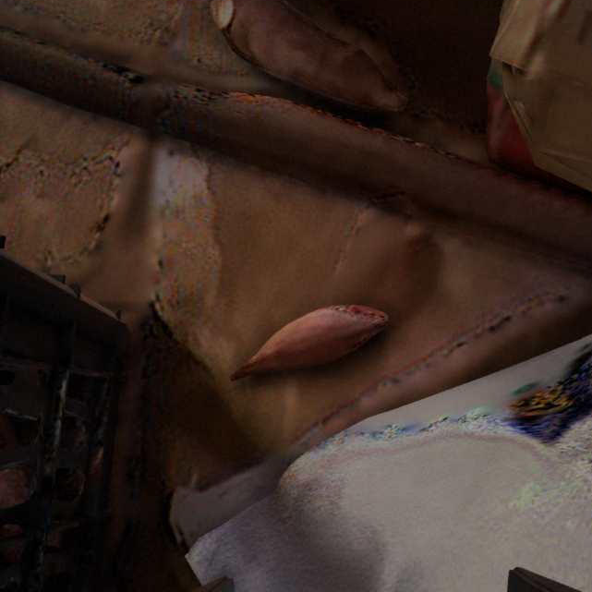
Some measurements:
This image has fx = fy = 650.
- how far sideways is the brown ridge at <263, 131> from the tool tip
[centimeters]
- 5.7 cm to the left
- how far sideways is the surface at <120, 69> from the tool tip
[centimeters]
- 15.0 cm to the left
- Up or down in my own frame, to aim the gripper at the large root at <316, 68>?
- up
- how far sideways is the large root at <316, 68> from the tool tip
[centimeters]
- 2.4 cm to the left
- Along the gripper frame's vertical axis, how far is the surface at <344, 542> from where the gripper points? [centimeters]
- 12.8 cm down
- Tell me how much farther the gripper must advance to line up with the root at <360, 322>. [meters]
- 0.213 m
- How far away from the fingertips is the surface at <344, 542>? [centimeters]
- 18.2 cm
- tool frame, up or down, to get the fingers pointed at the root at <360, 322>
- down
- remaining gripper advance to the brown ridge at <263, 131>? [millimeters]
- 293 mm
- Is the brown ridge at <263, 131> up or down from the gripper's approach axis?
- up
